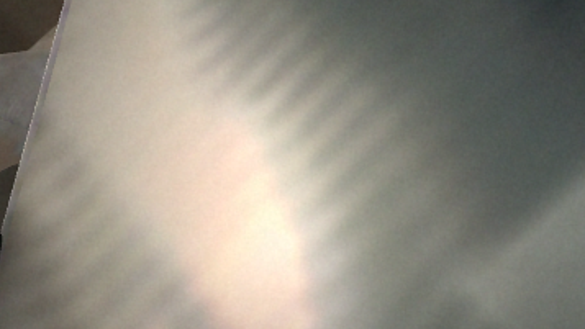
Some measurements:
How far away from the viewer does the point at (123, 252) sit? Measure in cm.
6.2

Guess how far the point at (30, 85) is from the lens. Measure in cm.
44.9

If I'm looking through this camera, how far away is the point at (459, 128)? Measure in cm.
5.8

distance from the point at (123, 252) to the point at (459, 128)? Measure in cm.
3.1

